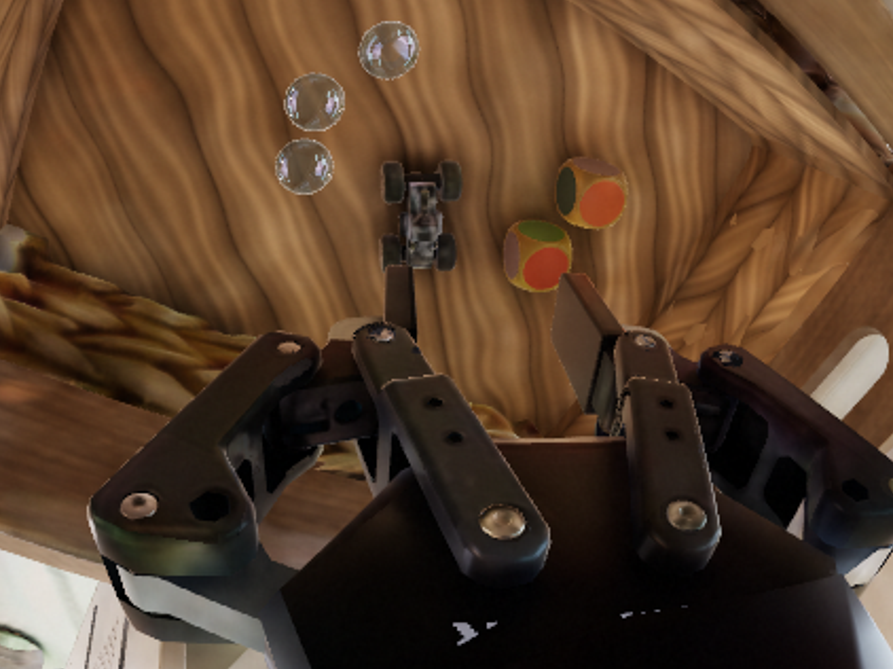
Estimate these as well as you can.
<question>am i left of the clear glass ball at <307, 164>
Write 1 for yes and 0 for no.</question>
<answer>0</answer>
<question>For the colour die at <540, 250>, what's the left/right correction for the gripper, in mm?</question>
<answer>24 to the right</answer>
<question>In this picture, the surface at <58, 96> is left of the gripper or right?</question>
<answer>left</answer>
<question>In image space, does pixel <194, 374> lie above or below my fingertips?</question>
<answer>below</answer>
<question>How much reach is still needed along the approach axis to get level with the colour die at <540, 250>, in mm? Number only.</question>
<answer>33</answer>
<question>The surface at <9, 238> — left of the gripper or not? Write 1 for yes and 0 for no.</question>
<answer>1</answer>
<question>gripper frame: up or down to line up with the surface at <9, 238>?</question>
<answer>up</answer>
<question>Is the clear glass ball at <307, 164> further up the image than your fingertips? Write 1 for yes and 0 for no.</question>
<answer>1</answer>
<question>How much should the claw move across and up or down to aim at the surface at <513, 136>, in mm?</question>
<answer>15 to the right, then 37 up</answer>
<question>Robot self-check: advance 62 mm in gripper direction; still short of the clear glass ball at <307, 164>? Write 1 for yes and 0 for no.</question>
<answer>0</answer>
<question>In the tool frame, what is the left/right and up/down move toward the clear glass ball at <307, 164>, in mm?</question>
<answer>51 to the left, then 30 up</answer>
